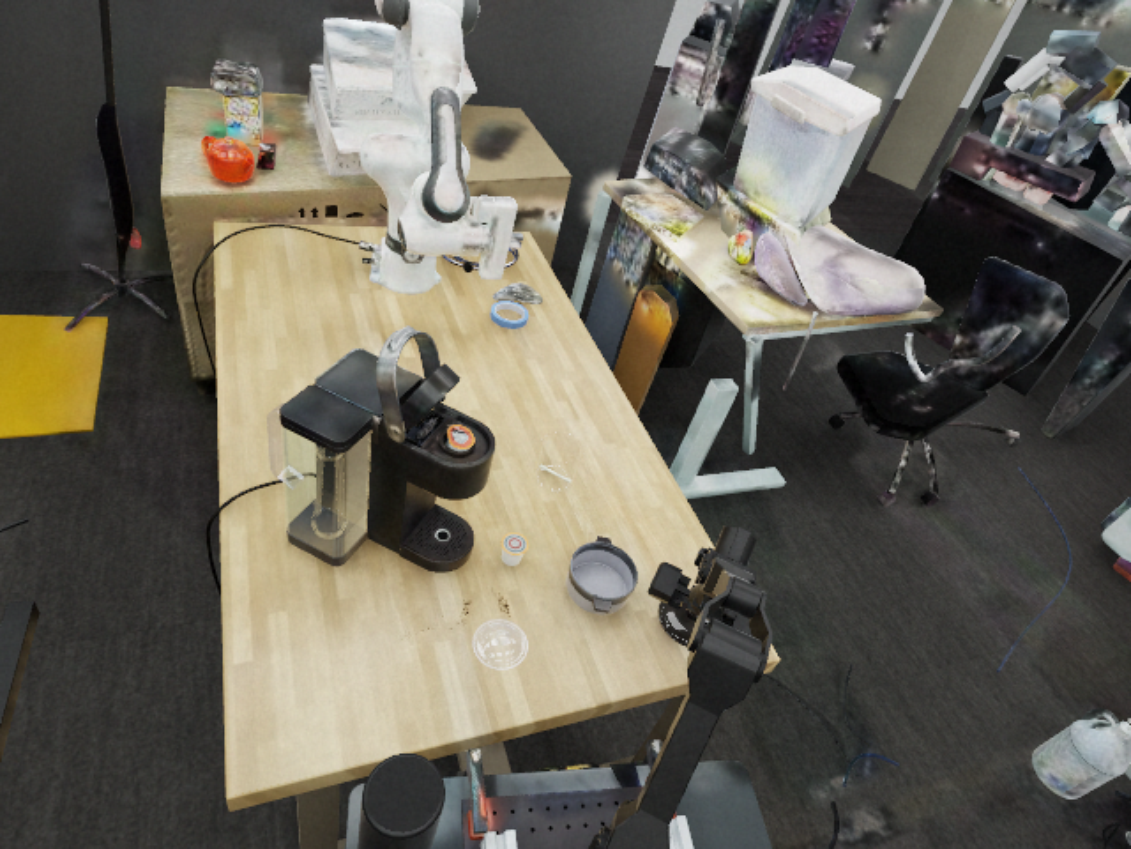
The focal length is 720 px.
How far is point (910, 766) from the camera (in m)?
1.980
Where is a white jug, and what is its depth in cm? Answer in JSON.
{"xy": [1061, 766], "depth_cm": 197.1}
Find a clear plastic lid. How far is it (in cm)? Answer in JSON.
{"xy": [492, 642], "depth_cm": 116.4}
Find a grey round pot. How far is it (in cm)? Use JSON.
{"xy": [599, 577], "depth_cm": 133.3}
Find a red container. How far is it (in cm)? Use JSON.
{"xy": [223, 163], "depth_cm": 190.9}
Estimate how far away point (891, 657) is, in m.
2.244
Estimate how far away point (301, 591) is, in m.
1.182
